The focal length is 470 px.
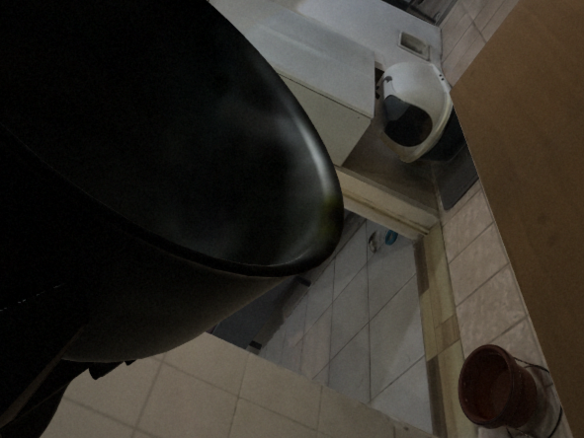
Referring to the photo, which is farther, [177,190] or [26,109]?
[177,190]

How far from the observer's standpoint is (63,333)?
7.3 cm

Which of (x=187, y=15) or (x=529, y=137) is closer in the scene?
(x=187, y=15)

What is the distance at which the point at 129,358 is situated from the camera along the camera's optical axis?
0.105 meters

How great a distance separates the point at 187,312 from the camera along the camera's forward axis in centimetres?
9.2

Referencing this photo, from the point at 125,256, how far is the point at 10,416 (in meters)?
0.040

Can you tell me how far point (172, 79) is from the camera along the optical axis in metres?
0.171

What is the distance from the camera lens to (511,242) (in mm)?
337

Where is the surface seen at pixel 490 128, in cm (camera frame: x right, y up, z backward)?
(16.8, 8.2, -42.0)

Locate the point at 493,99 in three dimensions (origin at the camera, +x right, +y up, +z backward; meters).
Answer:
(0.178, 0.113, -0.436)

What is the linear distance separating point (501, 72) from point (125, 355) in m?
0.442

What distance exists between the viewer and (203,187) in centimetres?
17.6

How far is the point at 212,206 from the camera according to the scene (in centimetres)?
17.3

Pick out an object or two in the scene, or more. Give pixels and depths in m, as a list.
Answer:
- brown clay water bowl (490, 371): 1.308 m
- round metal container (132, 123): 0.174 m

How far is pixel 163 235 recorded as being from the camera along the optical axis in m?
0.159

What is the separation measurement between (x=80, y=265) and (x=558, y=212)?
0.303 m

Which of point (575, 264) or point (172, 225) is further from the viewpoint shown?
point (575, 264)

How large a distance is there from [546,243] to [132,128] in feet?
0.840
